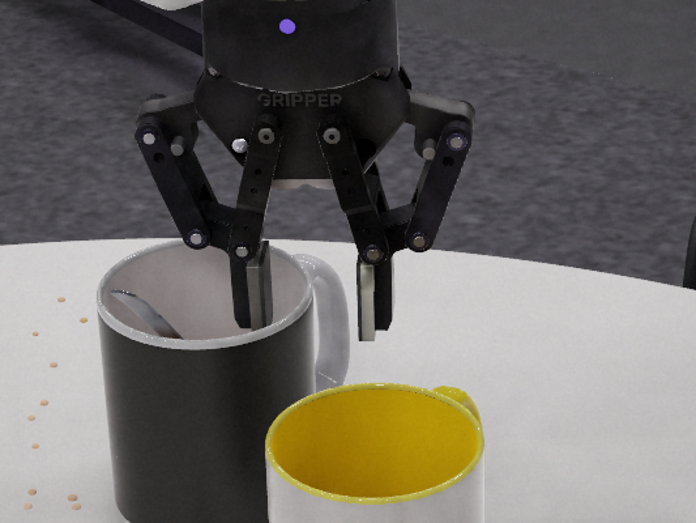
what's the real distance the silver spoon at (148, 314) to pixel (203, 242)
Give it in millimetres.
42 millimetres
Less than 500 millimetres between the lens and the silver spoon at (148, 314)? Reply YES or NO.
NO
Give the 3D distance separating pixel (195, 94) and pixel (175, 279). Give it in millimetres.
118 millimetres
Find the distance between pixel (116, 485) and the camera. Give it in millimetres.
1169 millimetres
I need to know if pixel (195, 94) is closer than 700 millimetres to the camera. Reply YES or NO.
NO
